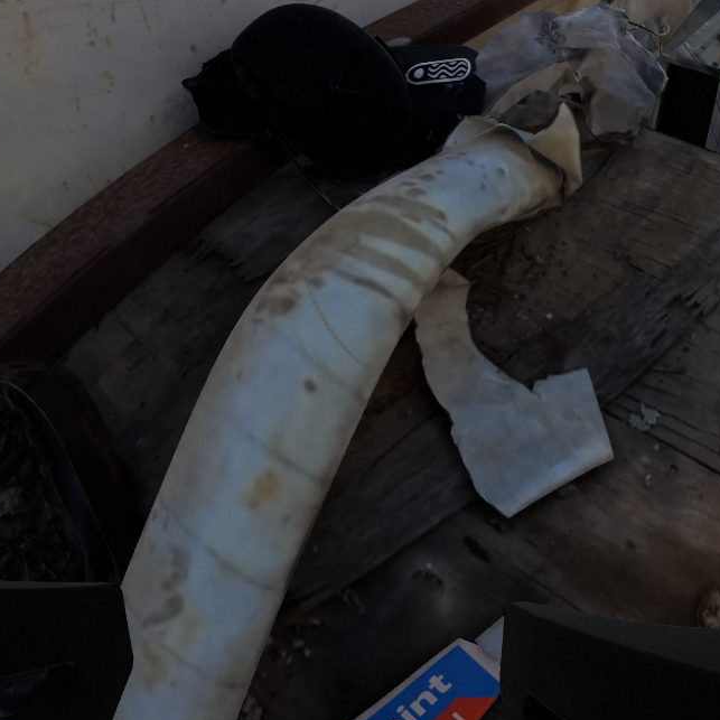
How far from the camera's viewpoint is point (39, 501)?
29.5 centimetres

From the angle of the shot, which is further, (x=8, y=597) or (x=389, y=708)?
(x=389, y=708)

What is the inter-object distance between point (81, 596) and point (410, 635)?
0.233m

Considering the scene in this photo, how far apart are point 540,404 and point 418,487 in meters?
0.085

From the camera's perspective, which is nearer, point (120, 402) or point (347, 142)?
point (120, 402)

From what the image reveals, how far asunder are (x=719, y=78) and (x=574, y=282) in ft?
3.843

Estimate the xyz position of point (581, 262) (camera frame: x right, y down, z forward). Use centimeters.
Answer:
(15.8, -6.8, 38.0)

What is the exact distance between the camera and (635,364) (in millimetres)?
328

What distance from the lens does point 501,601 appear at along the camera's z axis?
26.6 cm

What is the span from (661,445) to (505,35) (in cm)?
37.9

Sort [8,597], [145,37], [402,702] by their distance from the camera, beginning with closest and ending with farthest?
[8,597] → [402,702] → [145,37]

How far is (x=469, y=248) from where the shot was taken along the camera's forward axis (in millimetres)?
400

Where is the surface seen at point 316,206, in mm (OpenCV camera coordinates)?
(-36, -124, 449)

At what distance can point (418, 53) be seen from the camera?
0.505m

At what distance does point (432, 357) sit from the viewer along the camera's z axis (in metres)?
0.330

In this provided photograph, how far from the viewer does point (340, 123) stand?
0.409 meters

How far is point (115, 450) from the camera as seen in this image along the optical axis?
342 mm
